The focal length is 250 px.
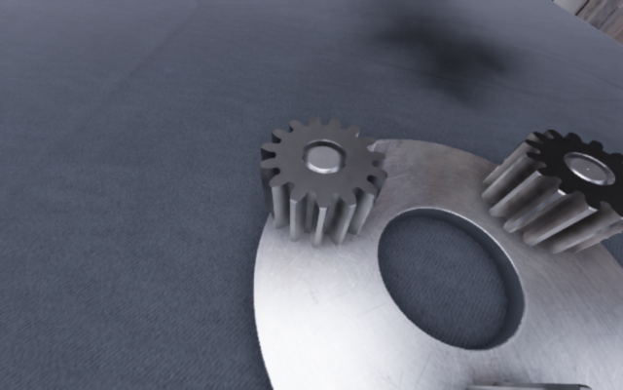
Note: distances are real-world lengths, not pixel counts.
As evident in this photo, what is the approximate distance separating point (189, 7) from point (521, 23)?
358mm

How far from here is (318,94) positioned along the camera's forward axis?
0.163 metres

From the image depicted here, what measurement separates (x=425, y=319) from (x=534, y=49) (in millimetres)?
294

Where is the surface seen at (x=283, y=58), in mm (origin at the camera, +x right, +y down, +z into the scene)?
(-21, -106, 190)

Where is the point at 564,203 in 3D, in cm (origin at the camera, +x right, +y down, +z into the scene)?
(8.6, 0.3, 8.4)

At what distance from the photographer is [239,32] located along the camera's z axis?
8.35 inches

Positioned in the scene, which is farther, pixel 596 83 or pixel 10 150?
pixel 596 83

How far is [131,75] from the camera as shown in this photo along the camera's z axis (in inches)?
6.35

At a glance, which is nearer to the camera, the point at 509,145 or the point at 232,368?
the point at 232,368

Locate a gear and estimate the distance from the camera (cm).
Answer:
[568, 199], 8.2 cm

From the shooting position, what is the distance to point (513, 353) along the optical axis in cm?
7.3

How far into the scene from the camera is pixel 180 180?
11.3cm

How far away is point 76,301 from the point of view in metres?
0.080

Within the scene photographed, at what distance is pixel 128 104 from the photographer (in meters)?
0.143

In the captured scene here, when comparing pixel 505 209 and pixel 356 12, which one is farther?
pixel 356 12

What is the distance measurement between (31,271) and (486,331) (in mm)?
158

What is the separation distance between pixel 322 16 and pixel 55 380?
0.306 meters

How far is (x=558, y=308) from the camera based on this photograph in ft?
0.269
